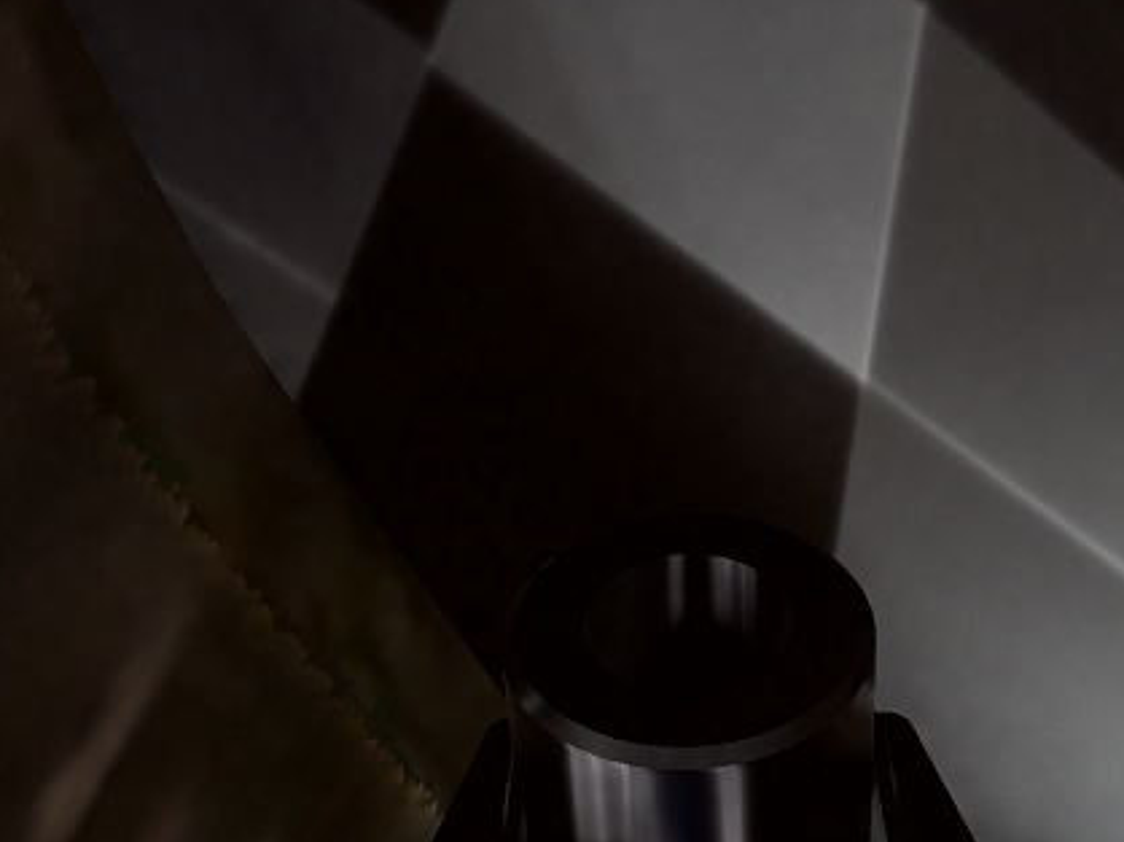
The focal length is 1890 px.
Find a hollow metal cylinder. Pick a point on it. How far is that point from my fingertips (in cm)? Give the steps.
Where the fingertips would meet: at (698, 735), depth ≈ 9.0 cm
Hollow metal cylinder: at (748, 800), depth ≈ 7.3 cm
Forward = object depth - fingertip depth = 7.3 - 9.0 = -1.7 cm
Right of the fingertips ≈ 0.2 cm
Down from the fingertips ≈ -0.1 cm
Straight-line distance = sqrt(forward^2 + right^2 + down^2) = sqrt((-1.7)^2 + 0.2^2 + (-0.1)^2) = 1.7 cm
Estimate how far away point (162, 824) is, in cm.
15.2
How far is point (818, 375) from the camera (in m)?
0.15
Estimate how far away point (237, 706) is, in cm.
16.1
